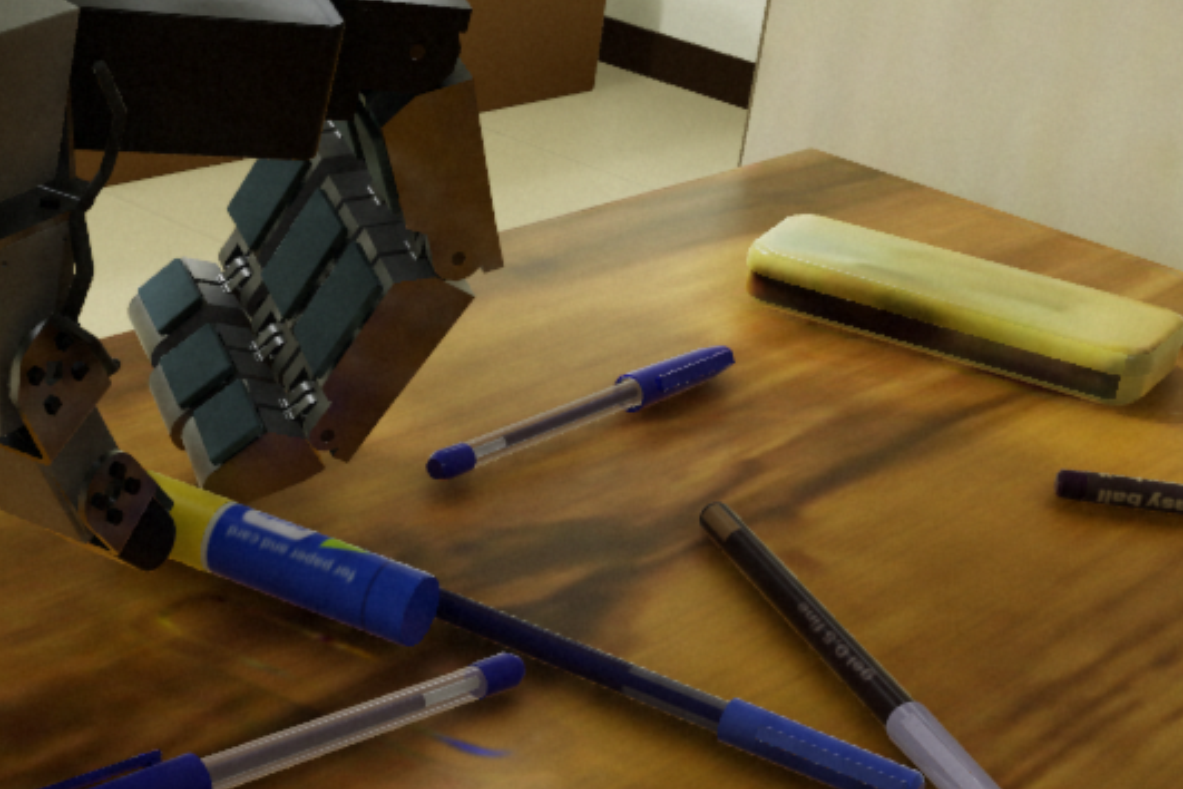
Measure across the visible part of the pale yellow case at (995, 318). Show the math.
Real size ≈ 15.1 cm
Edge pixels: (749, 253), (1173, 366)
Size in pixels = √((1173 − 749)² + (366 − 253)²) = 439 px
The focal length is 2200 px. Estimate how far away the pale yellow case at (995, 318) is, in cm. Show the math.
Distance = focal length × real size / size in pixels = 2200 × 15.1 / 439 = 75.7 cm
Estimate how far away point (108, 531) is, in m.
0.50
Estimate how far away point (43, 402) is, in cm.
45.8
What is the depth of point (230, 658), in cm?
51.7
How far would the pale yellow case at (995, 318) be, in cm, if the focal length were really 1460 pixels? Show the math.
Distance = focal length × real size / size in pixels = 1460 × 15.1 / 439 = 50.2 cm
